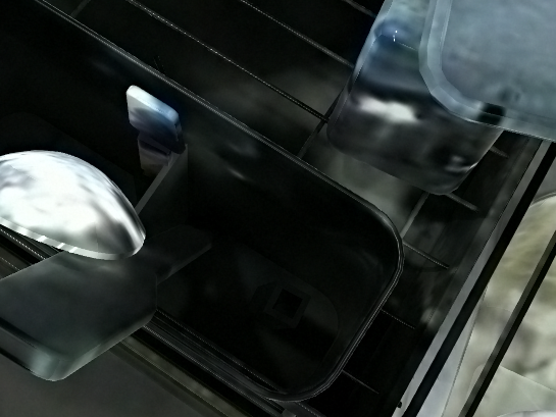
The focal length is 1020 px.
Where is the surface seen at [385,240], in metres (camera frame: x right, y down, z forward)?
(0.028, 0.008, 0.275)

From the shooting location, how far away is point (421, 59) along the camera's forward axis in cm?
31.8

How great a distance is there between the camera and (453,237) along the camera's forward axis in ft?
1.349

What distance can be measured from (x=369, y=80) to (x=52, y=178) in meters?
0.171

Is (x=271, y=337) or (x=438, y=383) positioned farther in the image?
(x=438, y=383)

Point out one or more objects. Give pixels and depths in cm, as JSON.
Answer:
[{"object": "metal spoon", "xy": [94, 219], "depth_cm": 19.8}, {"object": "black turner", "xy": [60, 329], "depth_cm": 16.4}, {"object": "utensil", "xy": [160, 124], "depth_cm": 26.5}]

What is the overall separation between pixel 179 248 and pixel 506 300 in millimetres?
324

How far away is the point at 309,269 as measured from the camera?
0.353m

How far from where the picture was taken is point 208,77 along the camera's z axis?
44.8cm

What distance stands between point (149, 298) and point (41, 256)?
158mm

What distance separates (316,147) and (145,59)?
0.085m

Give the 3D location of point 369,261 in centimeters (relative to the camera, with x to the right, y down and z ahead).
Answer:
(2.6, 1.5, 29.8)

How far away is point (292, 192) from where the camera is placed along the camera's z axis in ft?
0.956

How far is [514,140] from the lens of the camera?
425 mm

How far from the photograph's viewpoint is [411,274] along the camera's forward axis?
1.376ft

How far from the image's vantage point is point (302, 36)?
42.4 cm
